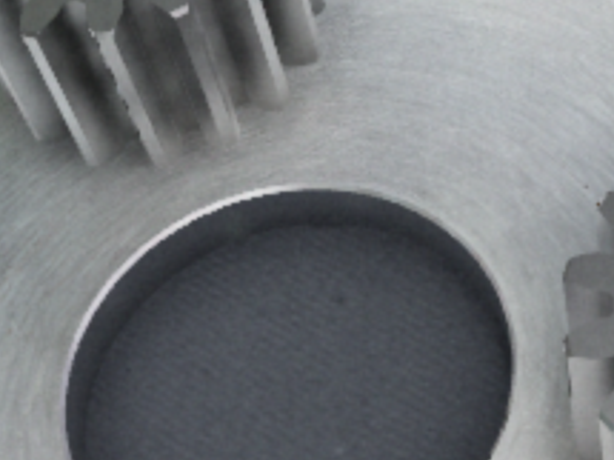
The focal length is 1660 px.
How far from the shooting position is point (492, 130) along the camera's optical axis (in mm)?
200

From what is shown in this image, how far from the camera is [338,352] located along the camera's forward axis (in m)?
0.196

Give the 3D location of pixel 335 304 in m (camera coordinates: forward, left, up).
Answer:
(0.200, -0.003, -0.009)

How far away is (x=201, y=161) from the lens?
0.206 meters

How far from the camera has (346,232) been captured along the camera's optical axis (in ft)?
0.675

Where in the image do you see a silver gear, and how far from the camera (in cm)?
(158, 75), 19.9 cm

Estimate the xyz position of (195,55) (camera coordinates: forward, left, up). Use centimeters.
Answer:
(19.2, 1.2, 2.0)

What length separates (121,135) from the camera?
0.208 meters

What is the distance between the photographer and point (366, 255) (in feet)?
0.667

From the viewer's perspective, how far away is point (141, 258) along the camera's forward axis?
200 millimetres

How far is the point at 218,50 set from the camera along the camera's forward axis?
201mm
